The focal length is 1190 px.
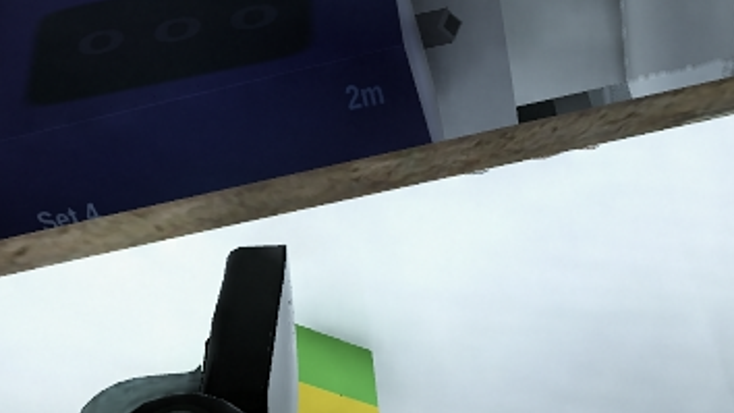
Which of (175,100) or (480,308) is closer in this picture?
(480,308)

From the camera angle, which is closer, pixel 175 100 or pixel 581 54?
pixel 175 100

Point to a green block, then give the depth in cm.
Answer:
(330, 370), 33.2 cm

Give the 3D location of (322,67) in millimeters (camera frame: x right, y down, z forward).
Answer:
(-16, -49, 428)

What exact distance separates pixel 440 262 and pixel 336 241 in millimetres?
30

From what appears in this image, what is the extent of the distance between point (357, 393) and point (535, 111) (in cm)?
107.8

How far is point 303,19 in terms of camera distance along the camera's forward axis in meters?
0.444

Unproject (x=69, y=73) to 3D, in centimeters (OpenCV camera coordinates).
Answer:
(-11.1, -4.9, 45.5)

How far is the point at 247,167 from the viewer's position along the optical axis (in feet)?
1.520

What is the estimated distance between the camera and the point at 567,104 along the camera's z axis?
5.907ft

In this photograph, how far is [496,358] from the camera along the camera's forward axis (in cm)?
35.8

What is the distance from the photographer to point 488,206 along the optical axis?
303 mm

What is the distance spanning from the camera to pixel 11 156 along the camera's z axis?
0.447m

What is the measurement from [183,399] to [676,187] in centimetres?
22.0

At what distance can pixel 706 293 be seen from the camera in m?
0.343

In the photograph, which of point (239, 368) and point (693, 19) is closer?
point (239, 368)

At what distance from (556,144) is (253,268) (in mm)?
166

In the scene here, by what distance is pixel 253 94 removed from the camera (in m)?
0.435
